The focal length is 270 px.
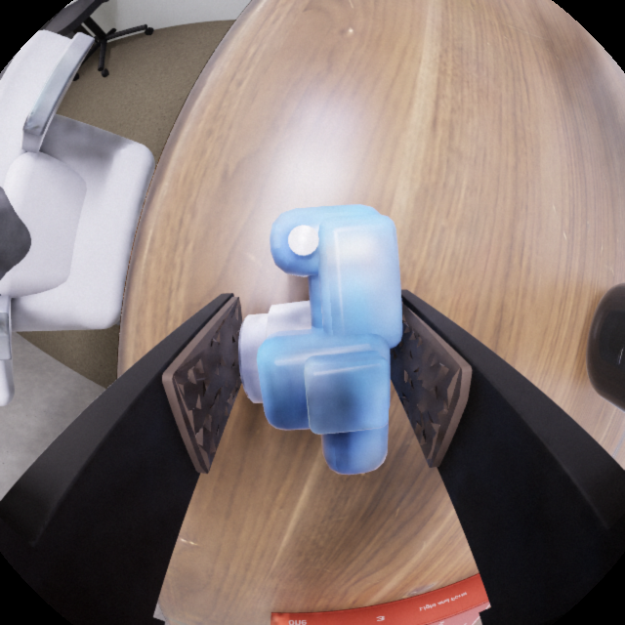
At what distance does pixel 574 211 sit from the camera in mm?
109

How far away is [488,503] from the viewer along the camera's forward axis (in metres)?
0.027

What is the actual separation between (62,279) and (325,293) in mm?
403

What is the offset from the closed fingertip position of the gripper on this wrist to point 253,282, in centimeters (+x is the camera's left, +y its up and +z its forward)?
(2.6, 1.9, 3.1)

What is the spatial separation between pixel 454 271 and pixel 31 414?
4.426 feet

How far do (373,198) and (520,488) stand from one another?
11.4 centimetres

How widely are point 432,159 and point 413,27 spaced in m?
0.108

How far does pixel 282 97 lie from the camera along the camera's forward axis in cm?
10.3

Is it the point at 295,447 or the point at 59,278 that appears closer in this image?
the point at 295,447

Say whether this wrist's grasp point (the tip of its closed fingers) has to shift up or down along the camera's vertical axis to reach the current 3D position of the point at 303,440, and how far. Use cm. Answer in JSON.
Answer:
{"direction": "down", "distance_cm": 5.8}

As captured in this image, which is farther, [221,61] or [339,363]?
[221,61]

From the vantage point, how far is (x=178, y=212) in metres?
0.110

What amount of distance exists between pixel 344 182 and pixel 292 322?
2.86 inches

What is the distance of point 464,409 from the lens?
0.039 m

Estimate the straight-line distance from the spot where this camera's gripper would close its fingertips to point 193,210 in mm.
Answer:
81

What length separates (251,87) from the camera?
4.02 inches

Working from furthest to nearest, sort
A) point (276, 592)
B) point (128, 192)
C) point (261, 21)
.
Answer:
point (128, 192)
point (276, 592)
point (261, 21)

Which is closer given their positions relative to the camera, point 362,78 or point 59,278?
point 362,78

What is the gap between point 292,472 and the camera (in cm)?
12.7

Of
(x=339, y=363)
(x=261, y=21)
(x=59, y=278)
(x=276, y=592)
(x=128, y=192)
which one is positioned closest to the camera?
(x=339, y=363)

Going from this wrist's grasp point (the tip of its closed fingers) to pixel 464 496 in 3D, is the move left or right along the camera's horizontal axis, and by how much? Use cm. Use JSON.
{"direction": "right", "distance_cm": 2.5}

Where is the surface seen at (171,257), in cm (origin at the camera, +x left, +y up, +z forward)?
(6.6, 2.6, 11.3)

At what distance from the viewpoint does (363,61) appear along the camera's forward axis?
10.0cm

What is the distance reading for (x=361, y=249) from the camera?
0.197 feet

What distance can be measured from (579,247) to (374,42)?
0.587 ft

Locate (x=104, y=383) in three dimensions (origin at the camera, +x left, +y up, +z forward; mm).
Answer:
(1029, -349, 1031)

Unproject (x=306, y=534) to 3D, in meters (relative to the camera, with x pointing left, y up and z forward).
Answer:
(0.004, -0.143, 0.134)
